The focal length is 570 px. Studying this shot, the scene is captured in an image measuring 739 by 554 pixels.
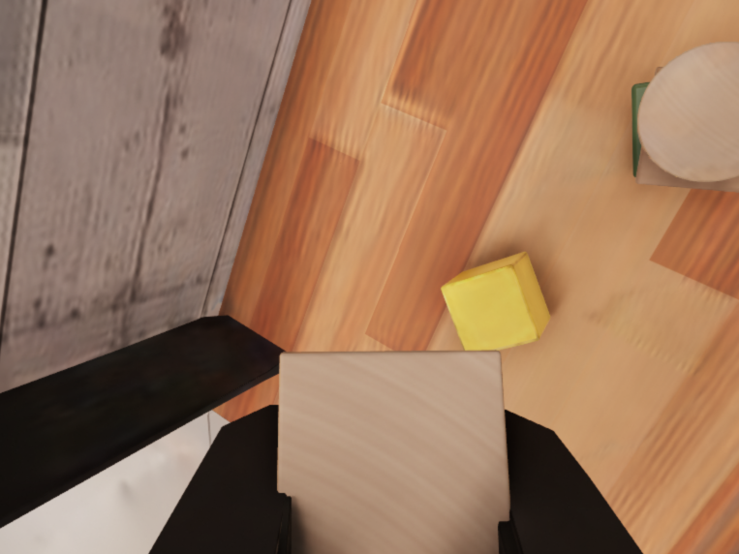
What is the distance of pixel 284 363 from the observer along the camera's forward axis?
0.074 m

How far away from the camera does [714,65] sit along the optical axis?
118 millimetres

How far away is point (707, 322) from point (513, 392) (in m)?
0.077

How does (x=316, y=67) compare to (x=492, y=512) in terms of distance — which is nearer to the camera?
(x=492, y=512)

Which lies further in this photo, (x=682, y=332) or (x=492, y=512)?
(x=682, y=332)

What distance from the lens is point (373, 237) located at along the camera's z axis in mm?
255

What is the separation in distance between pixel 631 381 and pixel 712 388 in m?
0.026

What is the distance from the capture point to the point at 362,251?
258mm

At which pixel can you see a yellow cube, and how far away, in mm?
[516, 301], 204 mm

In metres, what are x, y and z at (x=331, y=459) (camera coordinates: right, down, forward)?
(-0.005, 0.023, 0.071)

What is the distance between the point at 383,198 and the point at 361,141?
0.085ft

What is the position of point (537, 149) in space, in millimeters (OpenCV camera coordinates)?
(64, -49, 219)

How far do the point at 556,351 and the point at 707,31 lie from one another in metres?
0.123

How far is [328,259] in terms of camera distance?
10.49 inches

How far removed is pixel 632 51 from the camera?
200 mm

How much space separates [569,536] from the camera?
67 millimetres

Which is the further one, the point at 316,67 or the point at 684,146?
the point at 316,67

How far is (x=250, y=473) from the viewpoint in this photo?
0.073m
